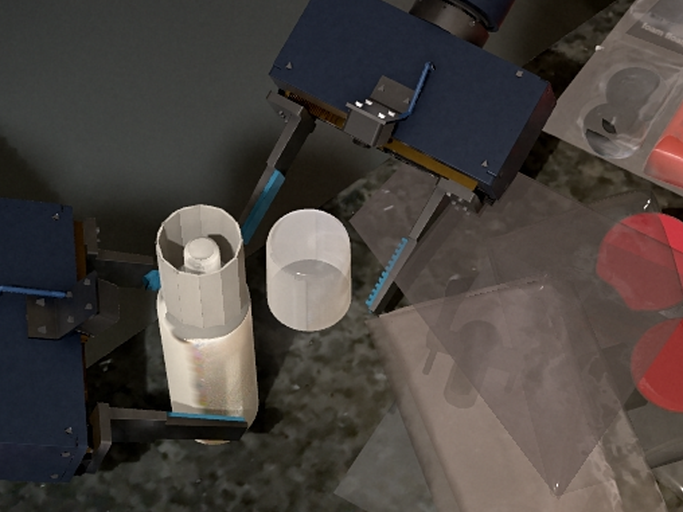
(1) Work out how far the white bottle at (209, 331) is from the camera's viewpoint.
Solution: I'd estimate 1.21 meters.
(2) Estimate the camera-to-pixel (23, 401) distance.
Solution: The depth is 1.19 meters.
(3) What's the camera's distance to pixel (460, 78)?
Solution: 1.34 meters, roughly.
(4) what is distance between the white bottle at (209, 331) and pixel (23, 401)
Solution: Estimated: 0.11 meters.
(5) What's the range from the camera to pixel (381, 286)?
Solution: Depth: 1.33 meters.
